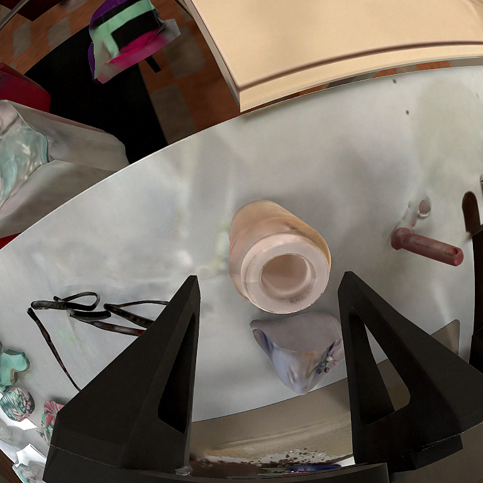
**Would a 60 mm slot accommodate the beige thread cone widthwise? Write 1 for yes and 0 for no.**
1

